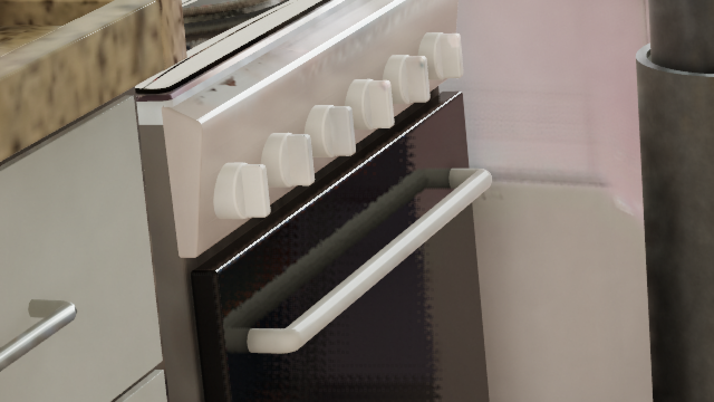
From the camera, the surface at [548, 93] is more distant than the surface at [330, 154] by 0.43 m.
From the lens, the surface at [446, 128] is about 2.23 m away.
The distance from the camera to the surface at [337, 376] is 2.02 m.
